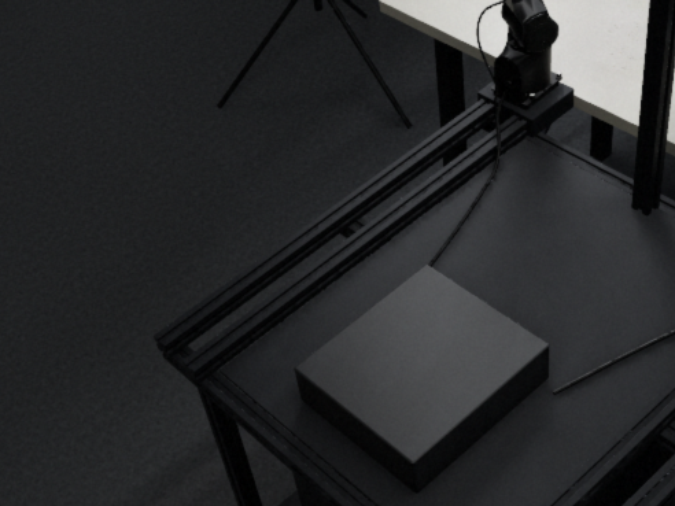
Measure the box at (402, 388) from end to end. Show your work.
Real span: about 26.9 cm
Edge pixels: (348, 437), (494, 308)
Span in the image = sqrt((494 - 348)^2 + (437 - 308)^2) = 195 px
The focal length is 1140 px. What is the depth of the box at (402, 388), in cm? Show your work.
Distance from the camera = focal length * real span / span in the image = 1140 * 26.9 / 195 = 157.3 cm
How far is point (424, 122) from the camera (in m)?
3.12
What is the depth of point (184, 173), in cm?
311.9
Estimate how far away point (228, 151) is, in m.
3.16
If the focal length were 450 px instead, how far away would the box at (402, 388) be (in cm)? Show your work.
Distance from the camera = focal length * real span / span in the image = 450 * 26.9 / 195 = 62.1 cm
